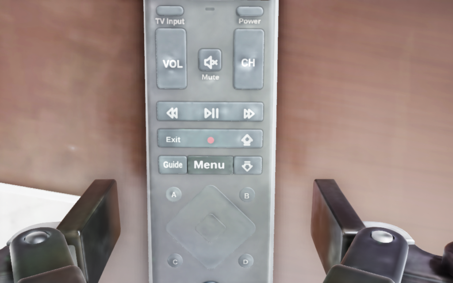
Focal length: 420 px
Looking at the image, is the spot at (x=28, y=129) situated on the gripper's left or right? left
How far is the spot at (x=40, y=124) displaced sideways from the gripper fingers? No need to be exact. left 7 centimeters
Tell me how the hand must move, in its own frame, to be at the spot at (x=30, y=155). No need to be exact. left 7 centimeters / up 1 centimeter / forward 2 centimeters
